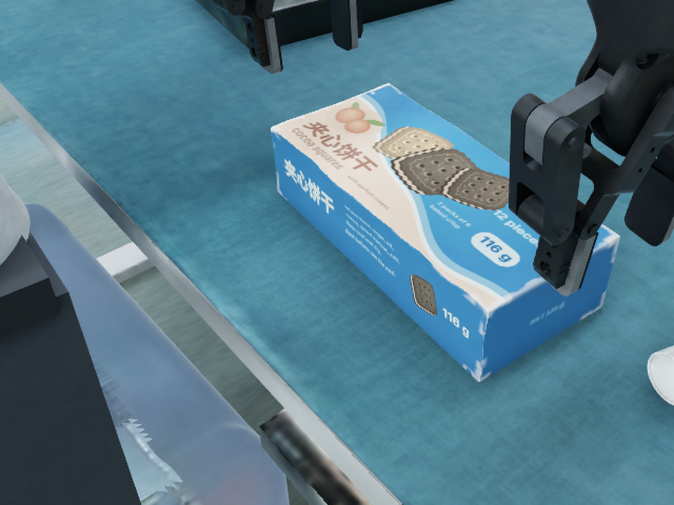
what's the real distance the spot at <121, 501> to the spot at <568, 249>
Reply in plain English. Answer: Measured point to point, the spot at <121, 501> and the spot at <568, 249> are 43 cm apart.
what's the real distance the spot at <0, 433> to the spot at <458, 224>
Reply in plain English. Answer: Measured point to point, the spot at <0, 433> and the spot at <458, 224> are 32 cm apart.
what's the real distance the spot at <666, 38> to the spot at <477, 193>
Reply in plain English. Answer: Measured point to point, the spot at <666, 38> and the spot at <477, 193> are 20 cm apart.
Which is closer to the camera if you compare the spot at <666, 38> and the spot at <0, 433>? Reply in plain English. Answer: Out of the spot at <666, 38> and the spot at <0, 433>, closest to the camera is the spot at <666, 38>.
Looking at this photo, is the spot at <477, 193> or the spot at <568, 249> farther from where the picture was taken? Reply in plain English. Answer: From the camera's viewpoint, the farther of the spot at <477, 193> and the spot at <568, 249> is the spot at <477, 193>.
